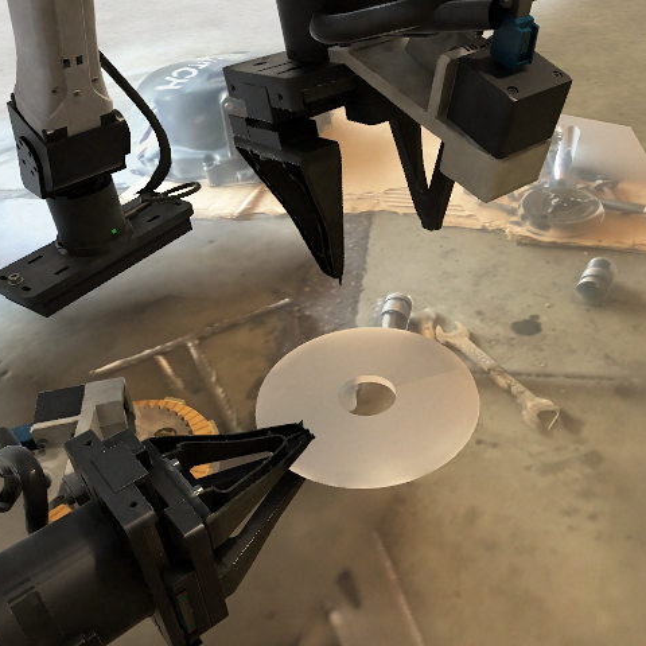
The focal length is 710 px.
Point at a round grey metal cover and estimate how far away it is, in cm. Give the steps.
Position in the image: (563, 210)
Endpoints: (518, 210), (604, 210)
Size in the image = 604 - 518 = 86 px
True size ≈ 8.5 cm
Distance from the camera = focal length × true size / size in the image = 710 × 8.5 / 86 = 70.2 cm
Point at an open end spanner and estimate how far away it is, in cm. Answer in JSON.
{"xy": [539, 416], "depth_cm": 50.7}
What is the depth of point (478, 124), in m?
0.249
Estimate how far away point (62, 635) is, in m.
0.278
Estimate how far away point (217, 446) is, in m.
0.346
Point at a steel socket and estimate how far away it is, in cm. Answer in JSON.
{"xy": [600, 283], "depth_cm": 60.9}
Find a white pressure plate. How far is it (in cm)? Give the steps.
Position in the image: (401, 450)
Endpoints: (255, 407), (478, 407)
Size in the image = 478 - 255 = 223 px
True size ≈ 11.9 cm
Distance from the camera = focal length × true size / size in the image = 710 × 11.9 / 223 = 37.9 cm
